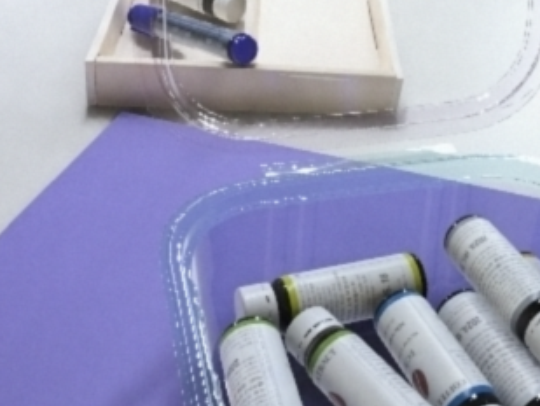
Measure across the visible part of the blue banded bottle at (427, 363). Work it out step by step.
True size ~ 2.3 cm
Endpoints: (408, 379), (457, 341)
Size in the image = sqrt((457 - 408)**2 + (379 - 341)**2) = 62 px
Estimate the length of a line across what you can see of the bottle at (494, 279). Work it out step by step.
True size ~ 2.3 cm
Endpoints: (480, 293), (521, 255)
Size in the image = sqrt((521 - 480)**2 + (293 - 255)**2) = 56 px
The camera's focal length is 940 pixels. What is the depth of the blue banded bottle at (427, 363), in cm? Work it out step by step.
Depth = focal length * true size / size in the image = 940 * 2.3 / 62 = 34.9 cm
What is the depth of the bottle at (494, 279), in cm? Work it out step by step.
Depth = focal length * true size / size in the image = 940 * 2.3 / 56 = 38.6 cm
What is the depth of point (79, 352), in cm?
36.7
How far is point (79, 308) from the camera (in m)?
0.388
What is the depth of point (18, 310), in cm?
38.4
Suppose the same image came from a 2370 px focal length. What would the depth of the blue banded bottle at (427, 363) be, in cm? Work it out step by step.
Depth = focal length * true size / size in the image = 2370 * 2.3 / 62 = 87.9 cm
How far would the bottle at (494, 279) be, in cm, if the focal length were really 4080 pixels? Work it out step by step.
Depth = focal length * true size / size in the image = 4080 * 2.3 / 56 = 167.6 cm
